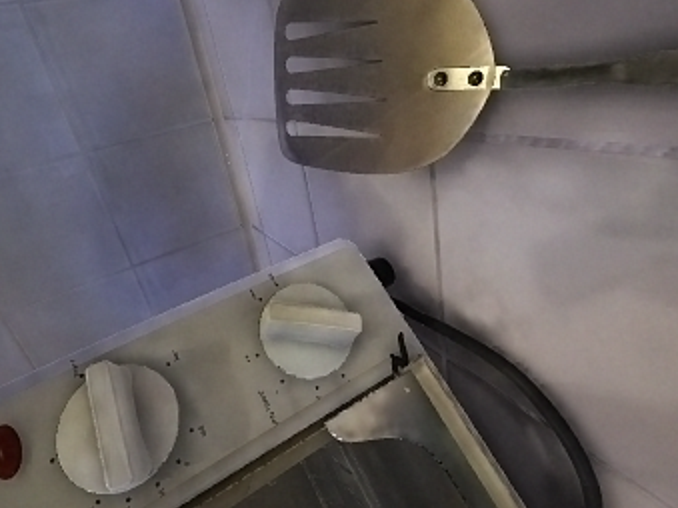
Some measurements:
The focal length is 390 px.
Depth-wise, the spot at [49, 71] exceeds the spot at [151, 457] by 139 mm.
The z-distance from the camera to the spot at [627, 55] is 98 mm.
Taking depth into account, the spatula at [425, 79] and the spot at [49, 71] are 297 mm apart.
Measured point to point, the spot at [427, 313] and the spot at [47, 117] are 313 mm apart.
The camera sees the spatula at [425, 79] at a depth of 132 mm.
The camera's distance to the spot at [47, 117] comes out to 274 mm.
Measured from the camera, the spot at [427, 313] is 206 mm away.
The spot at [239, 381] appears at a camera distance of 147 mm.
